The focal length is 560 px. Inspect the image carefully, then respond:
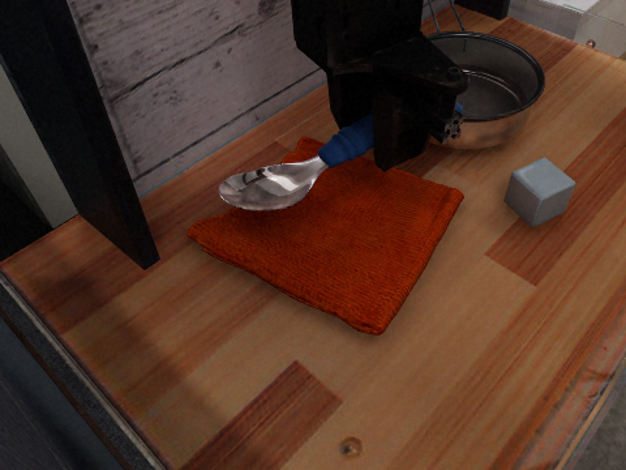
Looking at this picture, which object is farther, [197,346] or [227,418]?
[197,346]

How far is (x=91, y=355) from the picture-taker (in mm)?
264

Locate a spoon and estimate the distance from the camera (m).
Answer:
[268,188], 0.266 m

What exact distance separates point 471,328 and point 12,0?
229mm

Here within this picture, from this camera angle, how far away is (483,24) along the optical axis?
43.9 cm

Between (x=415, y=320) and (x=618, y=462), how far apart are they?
628mm

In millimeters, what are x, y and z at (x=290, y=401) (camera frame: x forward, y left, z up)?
(243, 10, -72)

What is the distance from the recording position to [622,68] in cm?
39.0

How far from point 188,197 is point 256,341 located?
0.351 ft

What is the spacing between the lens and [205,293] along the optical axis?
0.930 ft

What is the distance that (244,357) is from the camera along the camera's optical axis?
0.848ft

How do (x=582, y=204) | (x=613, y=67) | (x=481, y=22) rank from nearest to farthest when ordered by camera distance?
1. (x=582, y=204)
2. (x=613, y=67)
3. (x=481, y=22)

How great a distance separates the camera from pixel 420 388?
242 millimetres

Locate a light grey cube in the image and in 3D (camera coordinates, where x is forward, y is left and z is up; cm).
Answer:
(544, 196), at (28.1, -12.0, 2.0)

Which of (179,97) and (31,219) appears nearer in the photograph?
(179,97)

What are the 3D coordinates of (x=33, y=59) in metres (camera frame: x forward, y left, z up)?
(0.229, 0.111, 0.070)

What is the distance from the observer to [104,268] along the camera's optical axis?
0.977 ft

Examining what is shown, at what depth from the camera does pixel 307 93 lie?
38.9 cm

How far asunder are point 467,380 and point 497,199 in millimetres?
117
